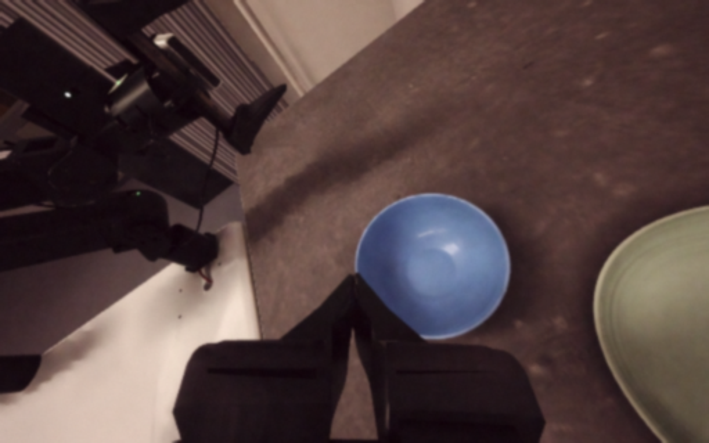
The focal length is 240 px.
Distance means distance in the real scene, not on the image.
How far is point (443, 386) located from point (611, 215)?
28.2 centimetres

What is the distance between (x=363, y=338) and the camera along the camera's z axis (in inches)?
3.58

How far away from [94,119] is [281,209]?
9.17 inches

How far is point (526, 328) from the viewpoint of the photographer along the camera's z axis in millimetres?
208

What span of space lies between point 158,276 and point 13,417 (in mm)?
385

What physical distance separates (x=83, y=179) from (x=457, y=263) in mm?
411

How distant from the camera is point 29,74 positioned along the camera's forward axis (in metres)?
0.20

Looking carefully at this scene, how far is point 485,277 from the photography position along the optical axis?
8.67 inches

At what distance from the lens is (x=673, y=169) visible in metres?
0.21

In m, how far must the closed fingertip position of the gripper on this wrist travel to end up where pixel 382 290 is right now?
0.14

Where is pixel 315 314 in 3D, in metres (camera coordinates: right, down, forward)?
(-0.014, 0.033, 0.084)

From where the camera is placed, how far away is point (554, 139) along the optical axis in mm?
267

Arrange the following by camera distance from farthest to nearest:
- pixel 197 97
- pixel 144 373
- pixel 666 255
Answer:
pixel 144 373 → pixel 197 97 → pixel 666 255

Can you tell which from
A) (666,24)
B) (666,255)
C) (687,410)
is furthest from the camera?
(666,24)

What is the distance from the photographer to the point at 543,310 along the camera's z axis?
209 mm

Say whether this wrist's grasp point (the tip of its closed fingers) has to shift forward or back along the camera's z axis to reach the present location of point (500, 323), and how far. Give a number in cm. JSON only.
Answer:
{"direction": "forward", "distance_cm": 9.1}

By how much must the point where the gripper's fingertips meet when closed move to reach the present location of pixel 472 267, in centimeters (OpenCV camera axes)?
(11.8, 1.3, 11.0)

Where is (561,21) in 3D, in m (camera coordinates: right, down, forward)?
(0.290, -0.280, 0.330)

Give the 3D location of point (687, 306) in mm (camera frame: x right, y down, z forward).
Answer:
(243, 62, 172)

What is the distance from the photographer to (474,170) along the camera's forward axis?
0.29 m

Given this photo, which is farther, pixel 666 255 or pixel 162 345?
pixel 162 345

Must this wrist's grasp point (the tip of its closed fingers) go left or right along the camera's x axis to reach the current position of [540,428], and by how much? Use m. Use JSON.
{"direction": "right", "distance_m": 0.032}

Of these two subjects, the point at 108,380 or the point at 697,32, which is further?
the point at 108,380

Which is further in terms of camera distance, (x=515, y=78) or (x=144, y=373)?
(x=144, y=373)

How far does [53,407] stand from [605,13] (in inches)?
41.73

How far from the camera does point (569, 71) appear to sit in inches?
11.56

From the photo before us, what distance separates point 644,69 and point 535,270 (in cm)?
26.0
